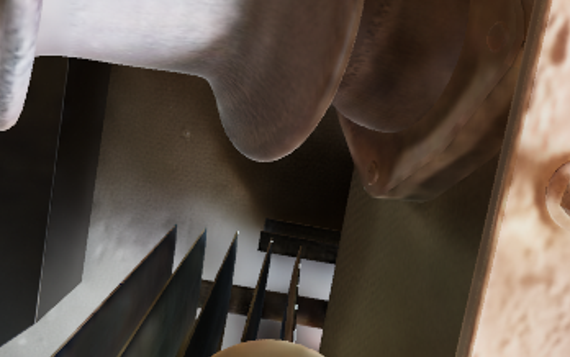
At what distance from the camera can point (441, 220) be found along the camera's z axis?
1.101ft

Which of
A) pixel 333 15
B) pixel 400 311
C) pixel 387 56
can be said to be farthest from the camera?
pixel 400 311

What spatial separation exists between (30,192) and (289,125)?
2.829 ft

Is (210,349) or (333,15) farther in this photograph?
(210,349)

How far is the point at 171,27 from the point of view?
0.26m

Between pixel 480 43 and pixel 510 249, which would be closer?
pixel 510 249

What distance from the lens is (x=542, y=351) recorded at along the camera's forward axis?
0.724 ft

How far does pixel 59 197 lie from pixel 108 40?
873 millimetres

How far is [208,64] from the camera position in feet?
0.91

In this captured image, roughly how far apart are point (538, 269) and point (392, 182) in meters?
0.11

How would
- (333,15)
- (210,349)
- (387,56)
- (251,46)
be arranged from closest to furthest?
(333,15) < (251,46) < (387,56) < (210,349)

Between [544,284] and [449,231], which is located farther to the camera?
[449,231]

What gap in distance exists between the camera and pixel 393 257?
14.65 inches

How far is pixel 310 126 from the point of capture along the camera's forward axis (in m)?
0.27

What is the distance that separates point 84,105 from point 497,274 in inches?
38.72

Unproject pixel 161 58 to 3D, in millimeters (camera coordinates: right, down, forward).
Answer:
(-45, -44, 269)

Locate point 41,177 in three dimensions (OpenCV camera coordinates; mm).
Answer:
(-347, -1, 1043)

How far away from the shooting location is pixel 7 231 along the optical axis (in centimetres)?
105.8

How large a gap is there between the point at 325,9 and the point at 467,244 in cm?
12.9

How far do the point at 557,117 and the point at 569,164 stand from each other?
1.5 centimetres

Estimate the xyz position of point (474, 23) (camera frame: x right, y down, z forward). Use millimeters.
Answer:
(74, -61, 280)

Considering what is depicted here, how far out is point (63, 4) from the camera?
239 millimetres

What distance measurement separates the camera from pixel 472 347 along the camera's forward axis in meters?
0.22
